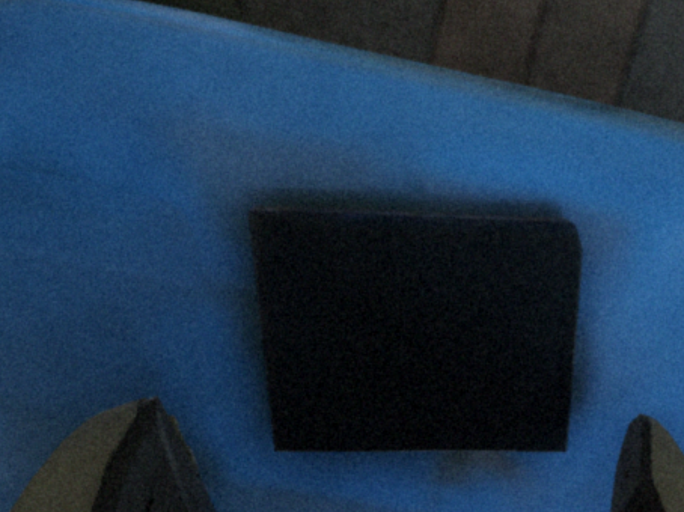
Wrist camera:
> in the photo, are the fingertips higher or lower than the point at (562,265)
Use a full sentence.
In the photo, the fingertips appear lower than the point at (562,265).
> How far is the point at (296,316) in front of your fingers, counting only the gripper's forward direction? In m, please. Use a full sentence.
Ignoring sideways offset, the point at (296,316) is ahead of the fingertips along the approach axis by 0.007 m.
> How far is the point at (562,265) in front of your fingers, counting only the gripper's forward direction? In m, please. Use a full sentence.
Ignoring sideways offset, the point at (562,265) is ahead of the fingertips along the approach axis by 0.012 m.
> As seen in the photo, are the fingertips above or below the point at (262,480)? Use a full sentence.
In the photo, the fingertips are above the point at (262,480).
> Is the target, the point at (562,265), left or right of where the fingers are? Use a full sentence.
With respect to the fingers, the point at (562,265) is located on the right.
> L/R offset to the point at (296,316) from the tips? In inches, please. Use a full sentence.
The sideways correction needed to align the end effector with the point at (296,316) is 0.9 in to the left.
